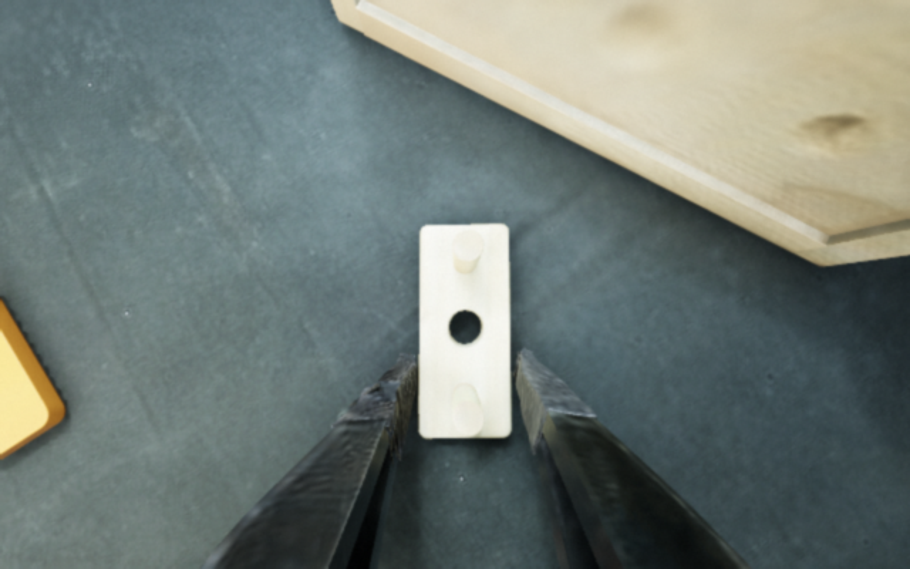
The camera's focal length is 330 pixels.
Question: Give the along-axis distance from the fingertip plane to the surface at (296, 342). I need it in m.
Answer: approximately 0.008 m

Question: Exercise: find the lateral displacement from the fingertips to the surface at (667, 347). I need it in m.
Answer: right by 0.073 m

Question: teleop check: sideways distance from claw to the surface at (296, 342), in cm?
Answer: left by 6.0 cm

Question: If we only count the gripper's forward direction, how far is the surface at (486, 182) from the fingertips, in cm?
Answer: approximately 5.0 cm

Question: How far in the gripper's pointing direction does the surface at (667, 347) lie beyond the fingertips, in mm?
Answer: approximately 7 mm

